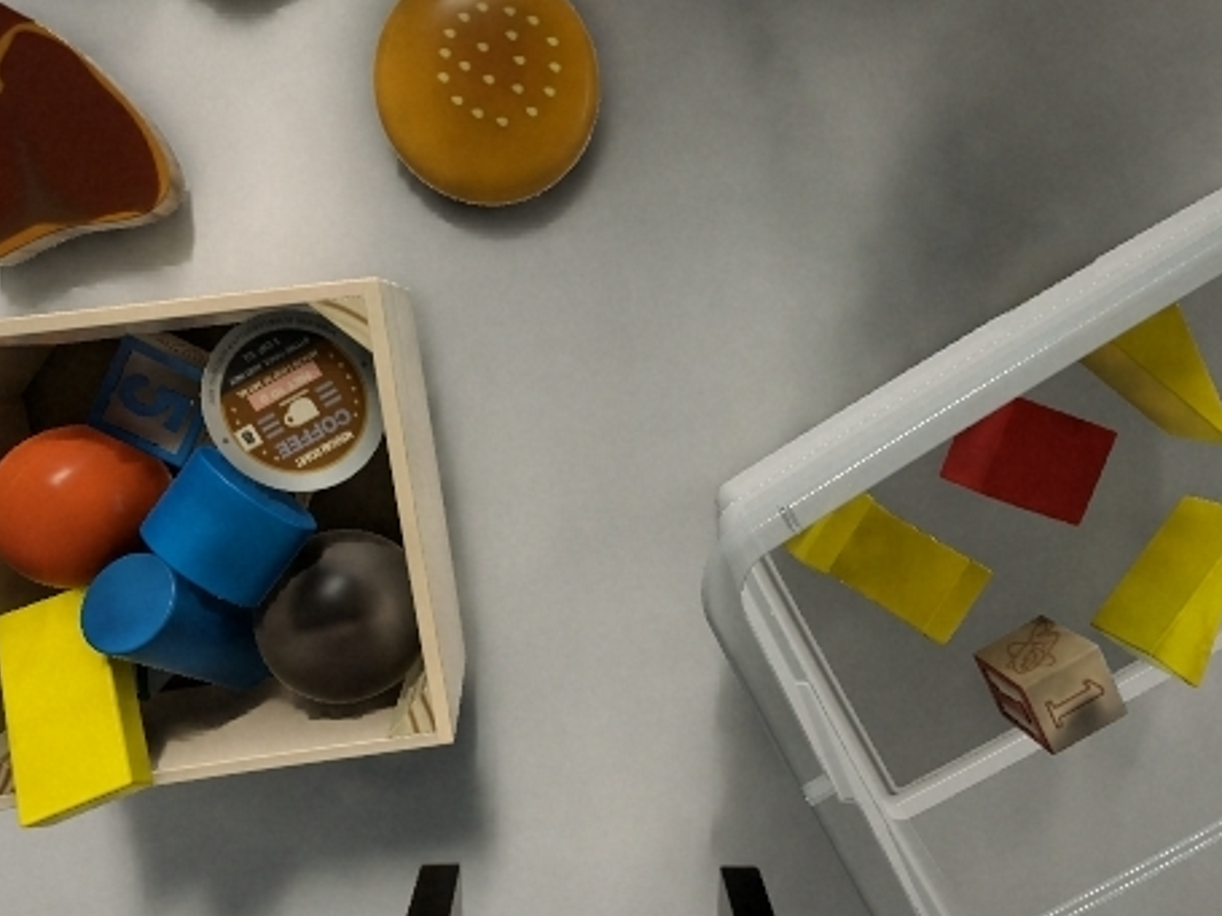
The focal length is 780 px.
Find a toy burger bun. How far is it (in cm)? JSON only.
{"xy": [465, 52], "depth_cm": 23.3}
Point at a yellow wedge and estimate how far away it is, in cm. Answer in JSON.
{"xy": [1183, 616], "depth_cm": 26.7}
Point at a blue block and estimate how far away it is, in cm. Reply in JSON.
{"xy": [229, 525], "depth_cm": 21.2}
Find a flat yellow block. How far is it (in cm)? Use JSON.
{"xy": [95, 721], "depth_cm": 21.1}
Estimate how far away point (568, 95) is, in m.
0.239
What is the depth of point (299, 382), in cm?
21.4
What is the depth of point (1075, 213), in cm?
27.4
